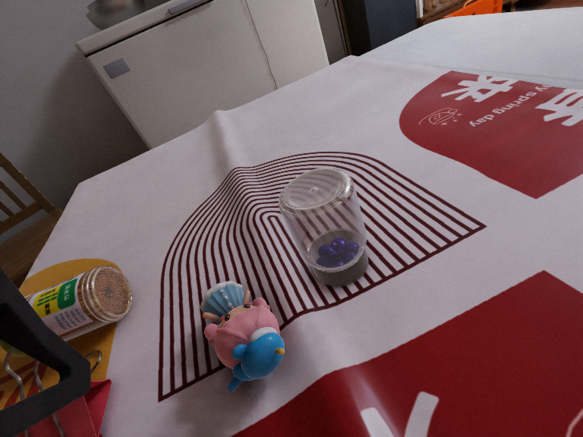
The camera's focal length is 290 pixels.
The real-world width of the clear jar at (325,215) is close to 1.5 inches.
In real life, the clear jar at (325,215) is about 2.3 inches long.
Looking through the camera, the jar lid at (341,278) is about 6.8 inches away.
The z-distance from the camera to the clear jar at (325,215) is 5.5 inches.
